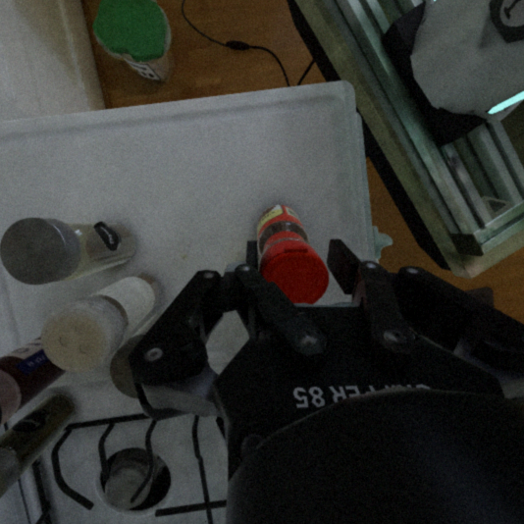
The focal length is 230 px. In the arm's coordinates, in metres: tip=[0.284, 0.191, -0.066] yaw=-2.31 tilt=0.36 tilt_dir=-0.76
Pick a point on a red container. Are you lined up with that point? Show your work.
Red container: at (287, 225)
Going straight down, the gripper lands at: (284, 247)
Error right in the picture ≈ -0.001 m
Error up in the picture ≈ 0.018 m
Picture right, in the arm's axes = (cos(yaw), sin(yaw)) = (cos(-2.31), sin(-2.31)) = (-0.674, -0.739)
Picture up, in the arm's axes = (-sin(yaw), cos(yaw)) = (0.739, -0.674)
Move = error right × picture right + error up × picture up = -0.001 × (-0.674, -0.739) + 0.018 × (0.739, -0.674) = (0.014, -0.011) m
New position = tip + move = (0.284, 0.191) + (0.014, -0.011) = (0.298, 0.180) m
Length of the move = √(0.014² + (-0.011)²) = 0.018 m
Lined up (within 0.02 m)? 0.018 < 0.02, so yes
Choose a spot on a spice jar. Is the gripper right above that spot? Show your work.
Spice jar: at (54, 418)
Going straight down, the gripper lands at: (284, 247)
Error right in the picture ≈ -0.263 m
Error up in the picture ≈ -0.202 m
Picture right, in the arm's axes = (cos(yaw), sin(yaw)) = (cos(-2.31), sin(-2.31)) = (-0.674, -0.739)
Picture up, in the arm's axes = (-sin(yaw), cos(yaw)) = (0.739, -0.674)
Move = error right × picture right + error up × picture up = -0.263 × (-0.674, -0.739) + (-0.202) × (0.739, -0.674) = (0.028, 0.331) m
New position = tip + move = (0.284, 0.191) + (0.028, 0.331) = (0.312, 0.522) m
Length of the move = √(0.028² + 0.331²) = 0.332 m
Lined up (within 0.02 m)? 0.332 ≥ 0.02, so no
